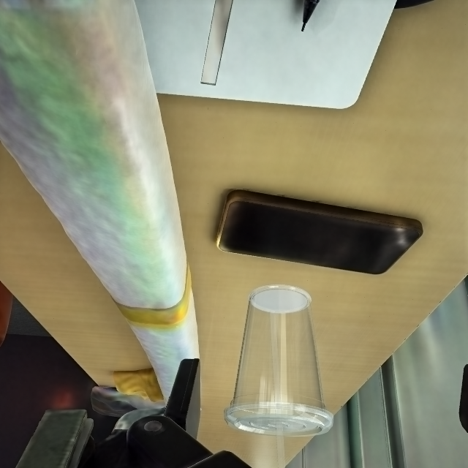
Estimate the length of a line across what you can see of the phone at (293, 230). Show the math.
Physical size ≈ 14.9 cm
Edge pixels: (220, 218), (407, 250)
Size in pixels = √((407 − 220)² + (250 − 218)²) = 190 px
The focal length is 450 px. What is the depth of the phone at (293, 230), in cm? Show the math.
Distance = focal length × physical size / size in pixels = 450 × 14.9 / 190 = 35.3 cm
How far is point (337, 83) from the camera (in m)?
0.221
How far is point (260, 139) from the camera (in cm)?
27.7
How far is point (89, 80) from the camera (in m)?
0.144
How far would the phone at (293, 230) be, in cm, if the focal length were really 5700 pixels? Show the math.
Distance = focal length × physical size / size in pixels = 5700 × 14.9 / 190 = 447.0 cm
